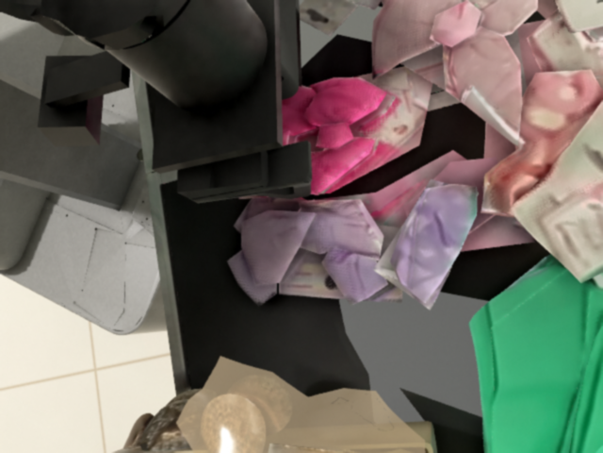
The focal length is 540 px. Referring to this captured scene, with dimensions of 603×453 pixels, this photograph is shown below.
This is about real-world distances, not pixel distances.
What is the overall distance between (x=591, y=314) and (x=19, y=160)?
2.205 feet

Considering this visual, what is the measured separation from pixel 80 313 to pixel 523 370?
0.79m

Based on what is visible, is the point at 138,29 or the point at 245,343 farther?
the point at 245,343

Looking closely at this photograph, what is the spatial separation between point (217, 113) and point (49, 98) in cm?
9.4

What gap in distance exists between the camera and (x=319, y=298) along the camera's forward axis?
342 mm

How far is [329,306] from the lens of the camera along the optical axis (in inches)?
13.37

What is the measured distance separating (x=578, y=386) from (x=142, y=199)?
76.2 cm

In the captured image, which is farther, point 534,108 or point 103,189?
point 103,189

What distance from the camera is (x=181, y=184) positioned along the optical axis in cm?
26.6

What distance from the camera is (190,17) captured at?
0.20m

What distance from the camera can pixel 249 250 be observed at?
13.26 inches

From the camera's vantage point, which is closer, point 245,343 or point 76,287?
point 245,343

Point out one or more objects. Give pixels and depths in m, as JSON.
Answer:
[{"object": "lilac bow", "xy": [431, 231], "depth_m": 0.288}]

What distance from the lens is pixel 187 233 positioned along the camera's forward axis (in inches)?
14.69

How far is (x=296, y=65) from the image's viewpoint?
0.27 metres

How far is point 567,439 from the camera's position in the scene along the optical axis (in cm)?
27.8

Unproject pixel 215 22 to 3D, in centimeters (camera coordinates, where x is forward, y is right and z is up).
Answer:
(21.0, -3.4, 7.9)

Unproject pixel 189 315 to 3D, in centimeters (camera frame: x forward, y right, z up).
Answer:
(36.4, -7.5, -6.0)
